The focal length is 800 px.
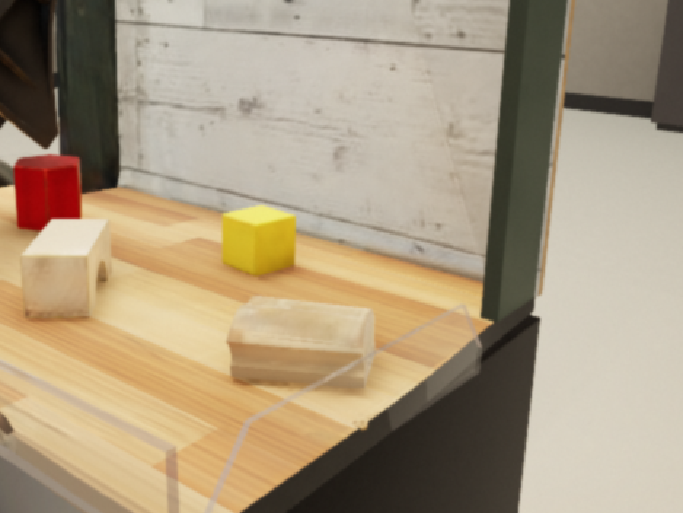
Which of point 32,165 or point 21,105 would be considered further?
point 32,165

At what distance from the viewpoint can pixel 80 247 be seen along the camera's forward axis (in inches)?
14.58

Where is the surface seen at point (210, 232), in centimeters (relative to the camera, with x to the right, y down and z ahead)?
(-8.2, -1.5, 50.0)

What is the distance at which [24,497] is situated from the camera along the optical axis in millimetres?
317

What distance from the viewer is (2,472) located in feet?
1.063

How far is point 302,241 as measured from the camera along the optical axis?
49.1 cm

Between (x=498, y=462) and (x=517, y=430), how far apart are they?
2.3 cm

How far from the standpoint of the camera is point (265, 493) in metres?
0.250

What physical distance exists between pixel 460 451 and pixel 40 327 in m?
0.198

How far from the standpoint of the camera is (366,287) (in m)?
0.420

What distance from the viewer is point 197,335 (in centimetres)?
35.5

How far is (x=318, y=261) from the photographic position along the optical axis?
456 mm

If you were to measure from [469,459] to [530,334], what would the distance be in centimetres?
7.4

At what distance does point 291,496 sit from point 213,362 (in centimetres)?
8.6

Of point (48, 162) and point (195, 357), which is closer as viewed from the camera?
point (195, 357)

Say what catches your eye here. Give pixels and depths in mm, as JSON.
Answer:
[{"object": "wooden block", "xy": [283, 325], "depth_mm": 313}, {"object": "red block", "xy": [38, 191], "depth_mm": 477}, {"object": "yellow box", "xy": [262, 230], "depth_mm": 421}]

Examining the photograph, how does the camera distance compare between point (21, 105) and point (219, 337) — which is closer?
point (219, 337)

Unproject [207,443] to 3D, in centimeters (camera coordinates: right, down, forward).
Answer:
(-4.5, 6.3, 27.5)
